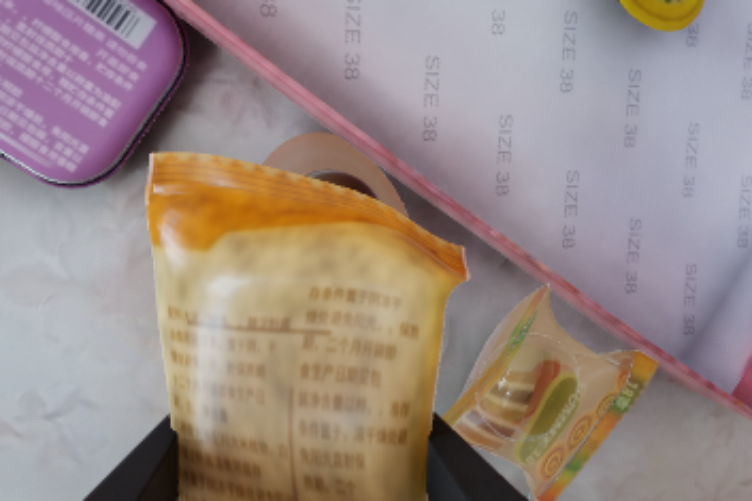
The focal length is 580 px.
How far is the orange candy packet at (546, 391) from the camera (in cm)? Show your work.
Real size ≈ 4.3 cm
Edge pixels: (485, 342), (606, 439)
Size in the image = √((606 − 485)² + (439 − 342)²) = 155 px
Depth = focal length × real size ÷ size in the image = 580 × 4.3 ÷ 155 = 16.1 cm
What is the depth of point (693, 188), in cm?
18.2
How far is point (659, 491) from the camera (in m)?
0.190
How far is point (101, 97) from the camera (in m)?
0.125
